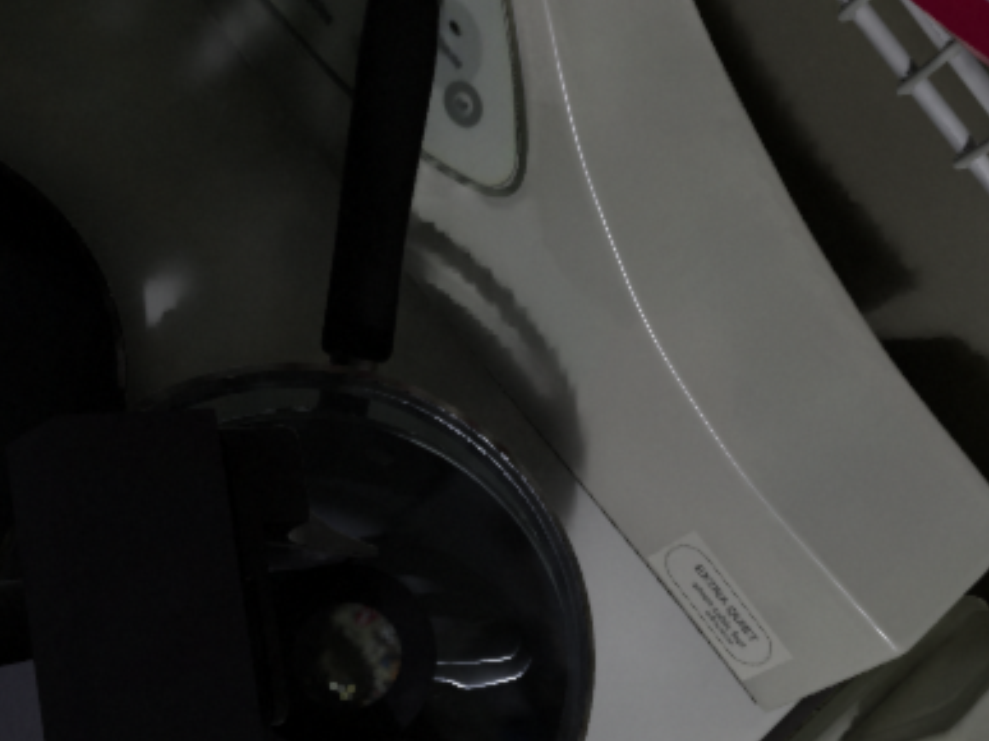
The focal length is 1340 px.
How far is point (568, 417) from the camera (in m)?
0.599
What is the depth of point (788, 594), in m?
0.588
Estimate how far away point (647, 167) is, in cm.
54.8
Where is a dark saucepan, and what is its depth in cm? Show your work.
Pixel: (399, 126)
Edge pixels: (343, 168), (416, 178)
Size in pixels = sqrt((416 - 343)**2 + (178 - 168)**2) = 74 px
True size ~ 2.6 cm
Distance = focal length * true size / size in pixels = 1340 * 2.6 / 74 = 47.1 cm
